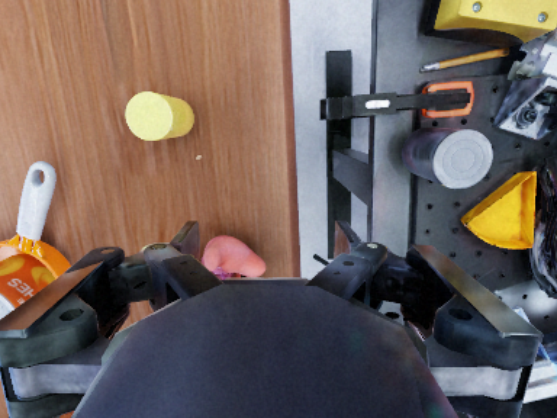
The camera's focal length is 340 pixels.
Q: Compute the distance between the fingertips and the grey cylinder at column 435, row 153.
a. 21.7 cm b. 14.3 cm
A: b.
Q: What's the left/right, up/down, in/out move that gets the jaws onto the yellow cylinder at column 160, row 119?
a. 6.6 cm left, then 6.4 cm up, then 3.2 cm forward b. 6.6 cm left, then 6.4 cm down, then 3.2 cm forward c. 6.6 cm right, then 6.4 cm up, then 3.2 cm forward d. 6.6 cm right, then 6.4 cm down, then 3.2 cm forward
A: a.
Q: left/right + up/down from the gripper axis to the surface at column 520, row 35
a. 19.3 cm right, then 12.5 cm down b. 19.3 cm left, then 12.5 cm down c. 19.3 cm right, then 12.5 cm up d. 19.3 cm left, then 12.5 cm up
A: c.
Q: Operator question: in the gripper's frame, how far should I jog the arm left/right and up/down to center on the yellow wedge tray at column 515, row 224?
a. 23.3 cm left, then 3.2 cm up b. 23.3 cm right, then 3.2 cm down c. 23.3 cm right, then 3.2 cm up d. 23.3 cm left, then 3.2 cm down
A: b.
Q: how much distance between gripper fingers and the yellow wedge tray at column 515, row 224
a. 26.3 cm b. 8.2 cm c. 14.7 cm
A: a.
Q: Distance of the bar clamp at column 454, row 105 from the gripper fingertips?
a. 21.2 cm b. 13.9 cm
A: a.
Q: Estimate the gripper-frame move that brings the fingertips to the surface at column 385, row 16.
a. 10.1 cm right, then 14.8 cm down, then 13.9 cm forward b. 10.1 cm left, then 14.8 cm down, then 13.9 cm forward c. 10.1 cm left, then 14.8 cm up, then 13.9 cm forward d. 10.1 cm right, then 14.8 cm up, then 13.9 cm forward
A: d.
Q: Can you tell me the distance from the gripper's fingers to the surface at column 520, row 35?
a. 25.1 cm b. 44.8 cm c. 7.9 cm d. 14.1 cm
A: a.
